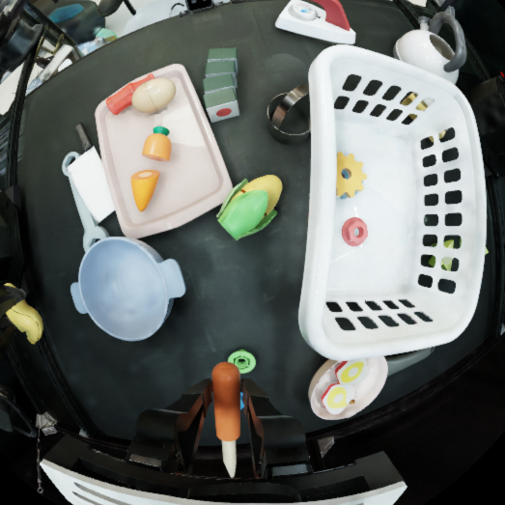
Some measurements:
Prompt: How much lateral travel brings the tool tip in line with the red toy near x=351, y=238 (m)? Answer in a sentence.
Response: Lining my fingers up with the red toy near x=351, y=238 takes a sideways move of 0.136 meters right.

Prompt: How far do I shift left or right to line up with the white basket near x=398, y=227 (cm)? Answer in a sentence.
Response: Seen from the wrist camera, the white basket near x=398, y=227 is offset from the fingertips by 21.3 centimeters right.

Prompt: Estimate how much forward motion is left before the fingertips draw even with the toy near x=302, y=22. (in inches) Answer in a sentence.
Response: For the fingertips to be even with the toy near x=302, y=22, the arm must advance 2.1 inches.

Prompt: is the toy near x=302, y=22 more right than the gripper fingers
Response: yes

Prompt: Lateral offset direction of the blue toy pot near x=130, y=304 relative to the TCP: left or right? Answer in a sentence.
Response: The blue toy pot near x=130, y=304 is positioned to the gripper's left.

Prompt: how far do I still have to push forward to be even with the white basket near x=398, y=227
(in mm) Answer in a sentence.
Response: The along-axis distance from the fingertips to the white basket near x=398, y=227 works out to 92 millimeters.

